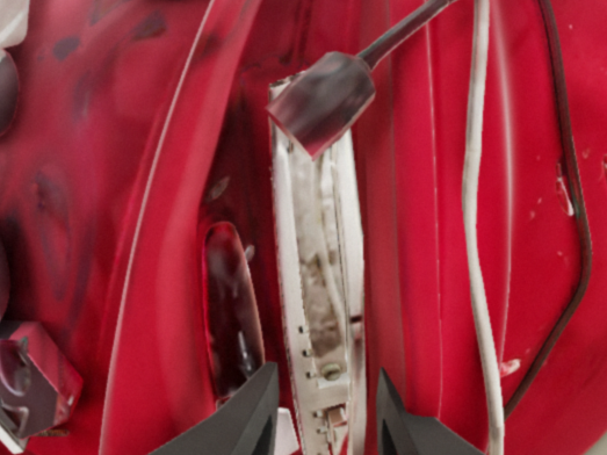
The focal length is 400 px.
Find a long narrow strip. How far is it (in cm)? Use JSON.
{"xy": [330, 296], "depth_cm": 10.8}
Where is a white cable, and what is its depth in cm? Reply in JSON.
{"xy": [498, 434], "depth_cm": 7.8}
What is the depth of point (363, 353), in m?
0.111
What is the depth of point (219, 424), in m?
0.065
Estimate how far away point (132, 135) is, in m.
0.099
